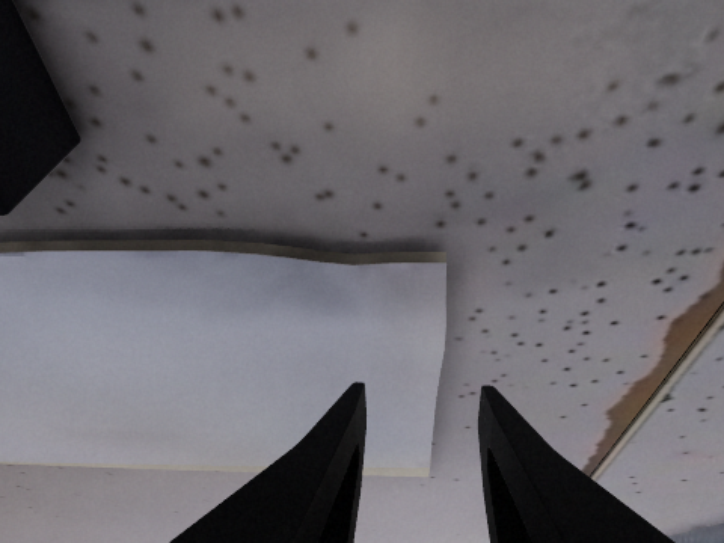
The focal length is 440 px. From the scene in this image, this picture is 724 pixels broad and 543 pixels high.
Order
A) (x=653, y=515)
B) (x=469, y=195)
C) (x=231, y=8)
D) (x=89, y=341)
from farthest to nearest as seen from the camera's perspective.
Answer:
(x=653, y=515) > (x=89, y=341) > (x=469, y=195) > (x=231, y=8)

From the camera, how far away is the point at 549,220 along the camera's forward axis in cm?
10.5

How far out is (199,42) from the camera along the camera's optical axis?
8.4cm

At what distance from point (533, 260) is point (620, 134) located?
0.039 metres

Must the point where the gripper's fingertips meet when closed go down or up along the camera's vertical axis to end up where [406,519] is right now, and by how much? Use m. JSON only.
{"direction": "down", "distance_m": 0.145}

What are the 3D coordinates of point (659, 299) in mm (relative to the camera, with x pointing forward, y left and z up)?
(121, -87, -8)

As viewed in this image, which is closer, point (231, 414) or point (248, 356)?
point (248, 356)

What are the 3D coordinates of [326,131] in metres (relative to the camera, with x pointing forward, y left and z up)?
(0.094, 0.007, 0.030)

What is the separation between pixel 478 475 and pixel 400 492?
5.7cm

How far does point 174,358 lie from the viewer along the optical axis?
6.23 inches

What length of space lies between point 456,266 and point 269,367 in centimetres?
7.8

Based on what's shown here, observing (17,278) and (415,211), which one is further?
(17,278)

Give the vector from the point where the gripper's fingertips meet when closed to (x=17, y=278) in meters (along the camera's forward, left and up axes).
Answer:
(0.019, 0.113, 0.032)

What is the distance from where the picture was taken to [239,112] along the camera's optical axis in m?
0.093

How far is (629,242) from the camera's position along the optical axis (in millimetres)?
107

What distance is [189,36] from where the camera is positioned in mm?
83

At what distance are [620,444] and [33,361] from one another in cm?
24.4

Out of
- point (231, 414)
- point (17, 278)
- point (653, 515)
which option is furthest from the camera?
point (653, 515)

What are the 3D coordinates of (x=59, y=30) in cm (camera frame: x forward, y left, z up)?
(8.5, 5.5, 4.4)

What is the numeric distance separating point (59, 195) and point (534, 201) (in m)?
0.117

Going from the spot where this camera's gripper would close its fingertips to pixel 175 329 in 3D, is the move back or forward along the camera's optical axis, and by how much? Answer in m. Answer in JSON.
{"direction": "forward", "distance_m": 0.031}

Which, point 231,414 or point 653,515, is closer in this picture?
point 231,414

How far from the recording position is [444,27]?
7.6cm

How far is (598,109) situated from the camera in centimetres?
8.3

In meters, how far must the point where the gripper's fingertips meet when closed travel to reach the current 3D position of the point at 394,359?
0.033

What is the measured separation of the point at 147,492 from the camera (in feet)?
1.015

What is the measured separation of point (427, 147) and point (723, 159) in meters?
0.063
